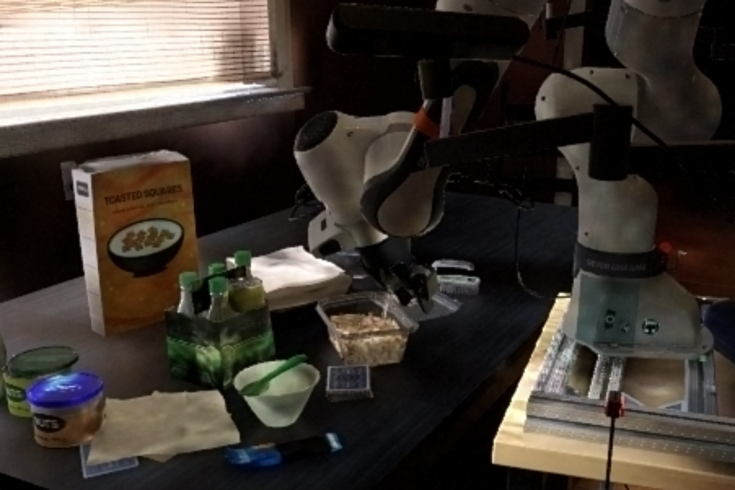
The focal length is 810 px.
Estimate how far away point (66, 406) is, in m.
1.034
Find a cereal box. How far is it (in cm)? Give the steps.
Position in the image: (155, 228)
Edge pixels: (129, 154), (150, 323)
Apparent span = sqrt((150 - 129)^2 + (323 - 154)^2) = 170 px
Real span: about 30.4 cm
Distance from the camera = focal length * real span / apparent span = 810 * 30.4 / 170 = 144.8 cm
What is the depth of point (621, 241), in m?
1.134
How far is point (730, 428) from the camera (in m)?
0.971
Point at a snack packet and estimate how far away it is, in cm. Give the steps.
Position in the image: (328, 445)
Edge pixels: (228, 459), (340, 443)
Apparent span = sqrt((340 - 228)^2 + (459 - 443)^2) = 113 px
Real span: about 14.2 cm
Distance from the camera = focal length * real span / apparent span = 810 * 14.2 / 113 = 101.8 cm
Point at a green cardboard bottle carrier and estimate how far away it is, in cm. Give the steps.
Position in the image: (245, 337)
Edge pixels: (166, 338), (270, 323)
Apparent span = sqrt((270 - 166)^2 + (338 - 323)^2) = 105 px
Real span: about 15.6 cm
Distance from the camera = focal length * real span / apparent span = 810 * 15.6 / 105 = 120.3 cm
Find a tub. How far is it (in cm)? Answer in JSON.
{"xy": [82, 419], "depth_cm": 105.1}
